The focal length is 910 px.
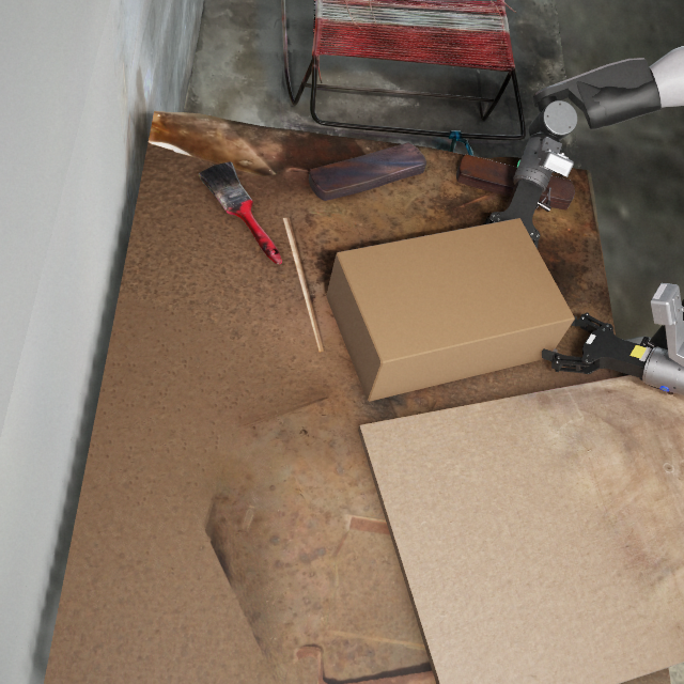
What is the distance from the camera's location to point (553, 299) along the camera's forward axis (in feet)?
4.417

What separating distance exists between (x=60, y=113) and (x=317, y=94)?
5.864 feet

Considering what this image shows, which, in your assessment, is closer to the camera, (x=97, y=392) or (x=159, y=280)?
(x=159, y=280)

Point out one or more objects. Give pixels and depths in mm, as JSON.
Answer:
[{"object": "brown wood bar", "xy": [481, 176], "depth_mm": 1587}, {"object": "red handled paint brush", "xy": [224, 180], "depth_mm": 1507}, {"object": "tan rectangular box", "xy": [408, 336], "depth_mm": 1273}]

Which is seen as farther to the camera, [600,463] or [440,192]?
[440,192]

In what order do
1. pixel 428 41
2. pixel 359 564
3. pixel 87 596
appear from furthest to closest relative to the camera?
pixel 428 41, pixel 359 564, pixel 87 596

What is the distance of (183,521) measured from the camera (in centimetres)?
120.3

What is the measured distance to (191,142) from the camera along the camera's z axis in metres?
1.559

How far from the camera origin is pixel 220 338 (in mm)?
1361

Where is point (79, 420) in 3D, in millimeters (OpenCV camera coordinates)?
(-386, 115, 1336)

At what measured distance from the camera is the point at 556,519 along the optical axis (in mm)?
1266

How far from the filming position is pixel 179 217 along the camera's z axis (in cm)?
146.9

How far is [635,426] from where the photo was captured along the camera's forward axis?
1.366 m

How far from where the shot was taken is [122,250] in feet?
5.356

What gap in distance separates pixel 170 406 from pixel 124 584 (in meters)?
0.258

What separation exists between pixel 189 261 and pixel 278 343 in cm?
20.1

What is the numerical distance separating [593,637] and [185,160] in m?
0.975

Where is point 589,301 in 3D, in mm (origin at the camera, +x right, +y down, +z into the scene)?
(409, -66, 1505)
